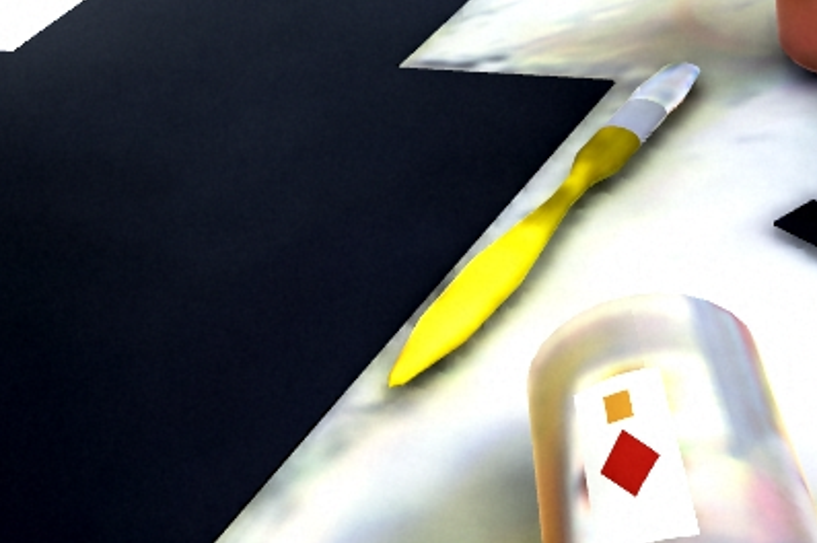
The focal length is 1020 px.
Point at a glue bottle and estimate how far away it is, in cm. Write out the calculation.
Location: (694, 445)
Endpoints: (541, 532), (814, 504)
Apparent size = √((814 − 541)² + (532 − 504)²) = 274 px
Actual size ≈ 5.8 cm
Depth = focal length × actual size ÷ apparent size = 1020 × 5.8 ÷ 274 = 21.6 cm
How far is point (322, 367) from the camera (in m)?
0.38
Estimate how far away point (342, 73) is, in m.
0.56
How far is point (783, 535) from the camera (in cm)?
20.7
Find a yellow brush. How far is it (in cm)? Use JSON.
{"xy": [480, 286], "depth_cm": 36.9}
